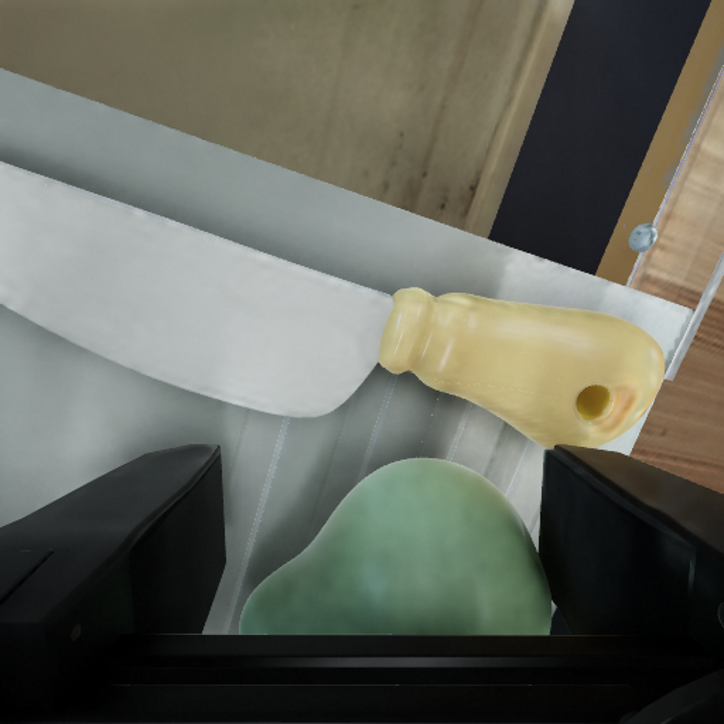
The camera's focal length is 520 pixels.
Prompt: Are you pointing at the spot at pixel [651, 416] closely enough that the miss is under 4 cm? Reply YES or NO.
Response: NO.

Prompt: Are you pointing at the spot at pixel [588, 354] closely enough that the miss is under 2 cm? Reply YES or NO.
Response: NO.

Prompt: Are you pointing at the spot at pixel [631, 398] closely enough that the miss is under 3 cm? Reply YES or NO.
Response: NO.

Prompt: How far is the spot at pixel [588, 354] from me, looking through this camera? [cm]
Response: 8.9

Prompt: If we only count the gripper's forward direction, how far is the spot at pixel [631, 398] from the fingertips? [cm]
Response: 0.9

Prompt: find the forward offset of the spot at pixel [651, 416] from the fingertips along the tool axis
[cm]
Response: 5.8

